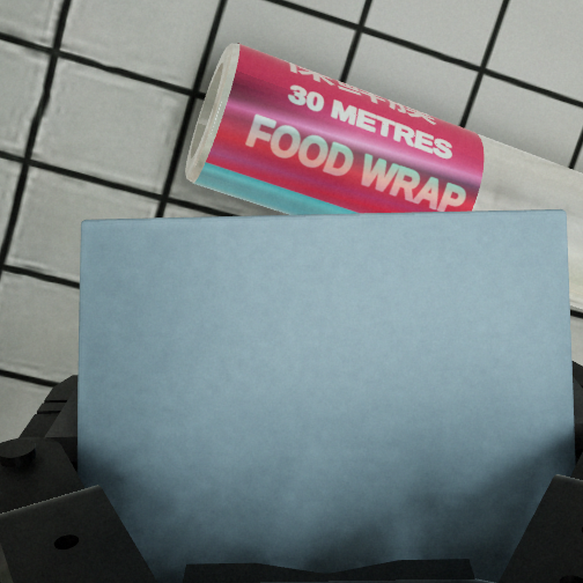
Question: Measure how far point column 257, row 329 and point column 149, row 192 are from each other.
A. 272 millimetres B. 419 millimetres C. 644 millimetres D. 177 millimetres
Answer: D

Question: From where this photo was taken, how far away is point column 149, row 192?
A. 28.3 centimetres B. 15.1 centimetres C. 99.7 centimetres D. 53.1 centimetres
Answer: A

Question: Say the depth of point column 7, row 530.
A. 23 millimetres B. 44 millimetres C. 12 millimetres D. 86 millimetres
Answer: D

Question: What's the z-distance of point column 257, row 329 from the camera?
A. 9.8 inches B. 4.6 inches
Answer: B

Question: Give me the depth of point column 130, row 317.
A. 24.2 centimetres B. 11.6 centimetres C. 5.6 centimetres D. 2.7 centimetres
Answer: B

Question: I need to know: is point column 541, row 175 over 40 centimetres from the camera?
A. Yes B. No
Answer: B

